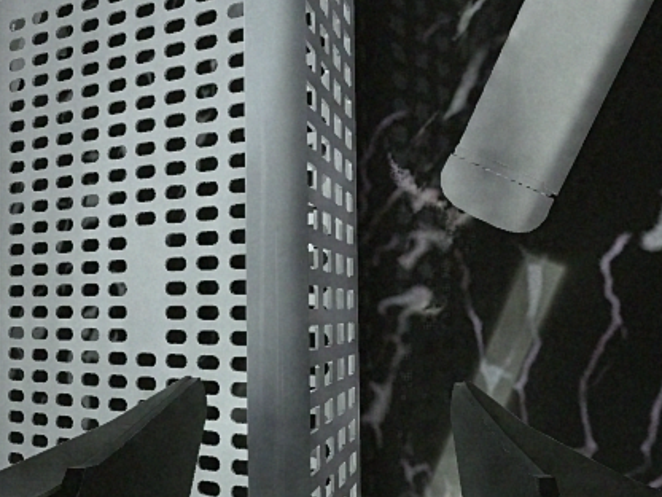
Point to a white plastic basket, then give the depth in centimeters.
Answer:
[145,281], 27.2 centimeters

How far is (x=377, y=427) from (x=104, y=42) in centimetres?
19.7

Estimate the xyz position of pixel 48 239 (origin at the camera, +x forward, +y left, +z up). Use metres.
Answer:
(0.303, 0.125, 0.004)

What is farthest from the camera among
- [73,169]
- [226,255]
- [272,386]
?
[73,169]

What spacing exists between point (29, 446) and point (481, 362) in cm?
21.2

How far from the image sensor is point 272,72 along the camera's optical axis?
0.13 meters

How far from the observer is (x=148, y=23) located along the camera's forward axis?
0.912 ft

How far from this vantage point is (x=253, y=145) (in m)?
0.13

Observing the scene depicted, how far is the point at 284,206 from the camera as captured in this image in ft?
0.41

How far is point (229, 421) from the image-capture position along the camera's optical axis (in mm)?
247

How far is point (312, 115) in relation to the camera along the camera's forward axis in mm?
172

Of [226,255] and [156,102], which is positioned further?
[156,102]

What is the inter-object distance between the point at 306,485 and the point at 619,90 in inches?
5.71

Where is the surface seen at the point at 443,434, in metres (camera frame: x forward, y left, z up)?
(0.213, -0.037, -0.061)

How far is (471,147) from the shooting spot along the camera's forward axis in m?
0.19

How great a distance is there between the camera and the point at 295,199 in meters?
0.12

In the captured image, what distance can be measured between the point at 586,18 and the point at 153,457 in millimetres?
150

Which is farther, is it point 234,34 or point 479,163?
point 234,34
